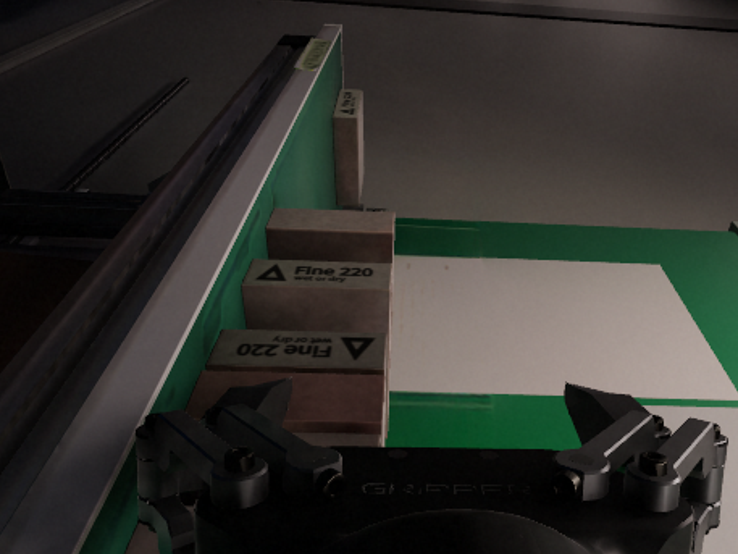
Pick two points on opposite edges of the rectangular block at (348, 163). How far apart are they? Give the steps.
Actual size ~ 11.9 cm
Endpoints: (348, 88), (348, 206)
Apparent size = 206 - 88 = 118 px
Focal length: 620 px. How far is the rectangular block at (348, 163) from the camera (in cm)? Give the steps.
Distance from the camera = focal length * actual size / apparent size = 620 * 11.9 / 118 = 62.5 cm
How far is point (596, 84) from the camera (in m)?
1.572
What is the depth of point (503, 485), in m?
0.123
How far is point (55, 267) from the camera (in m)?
0.656
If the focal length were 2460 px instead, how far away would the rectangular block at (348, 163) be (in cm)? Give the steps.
Distance from the camera = focal length * actual size / apparent size = 2460 * 11.9 / 118 = 248.1 cm
